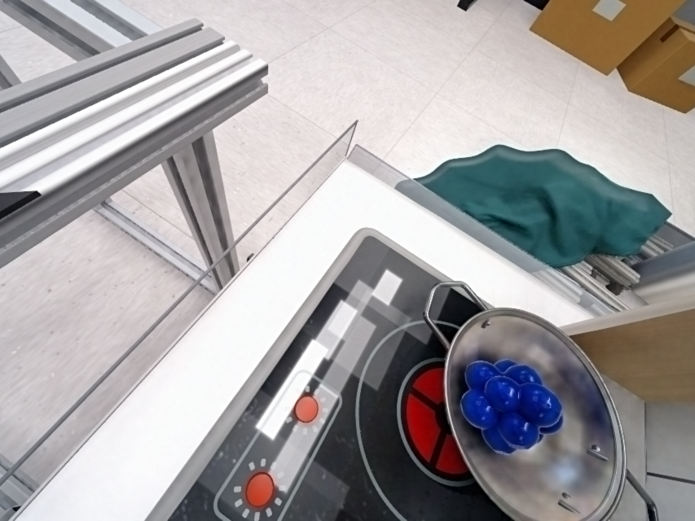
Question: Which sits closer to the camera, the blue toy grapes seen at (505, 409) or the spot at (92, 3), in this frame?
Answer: The blue toy grapes seen at (505, 409).

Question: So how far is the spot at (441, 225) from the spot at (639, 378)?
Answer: 15.7 cm.

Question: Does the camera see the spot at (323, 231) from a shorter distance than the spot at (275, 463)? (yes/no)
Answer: No.

